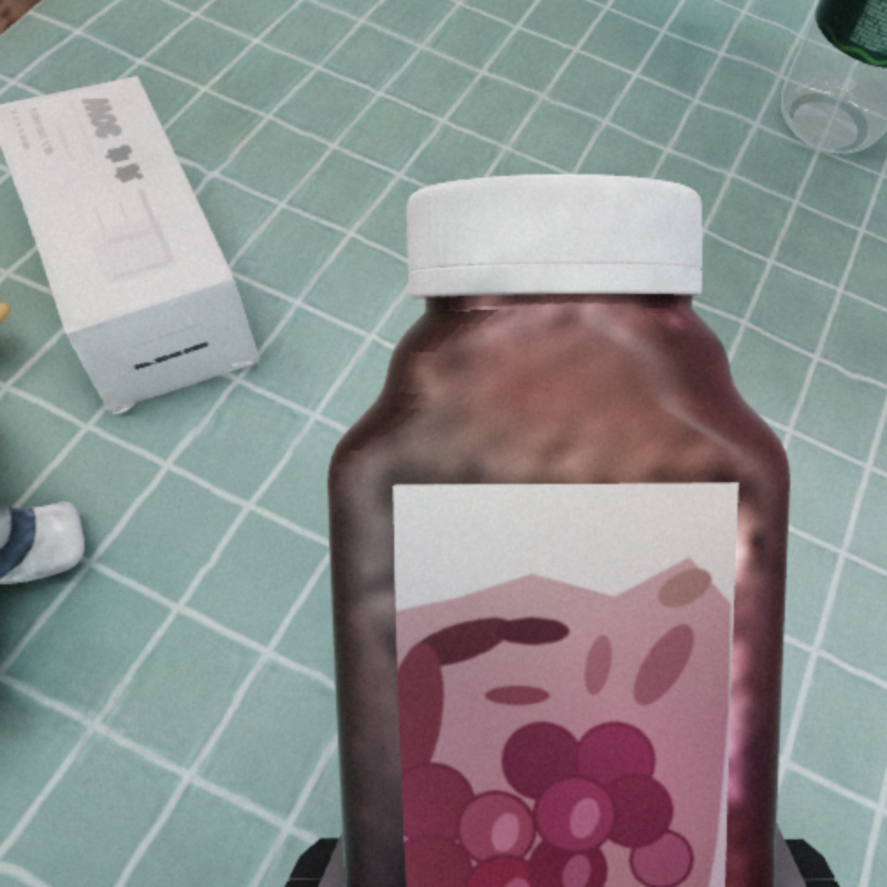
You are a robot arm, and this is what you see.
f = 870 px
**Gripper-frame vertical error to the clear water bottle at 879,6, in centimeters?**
Move 24.2 centimeters up.

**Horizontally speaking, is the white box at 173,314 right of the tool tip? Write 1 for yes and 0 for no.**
0

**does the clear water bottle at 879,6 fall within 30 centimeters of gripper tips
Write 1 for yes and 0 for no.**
0

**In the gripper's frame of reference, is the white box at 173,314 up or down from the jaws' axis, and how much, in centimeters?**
The gripper should go 9.6 centimeters up.

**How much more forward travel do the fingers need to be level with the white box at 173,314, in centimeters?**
It's 19.2 centimeters.

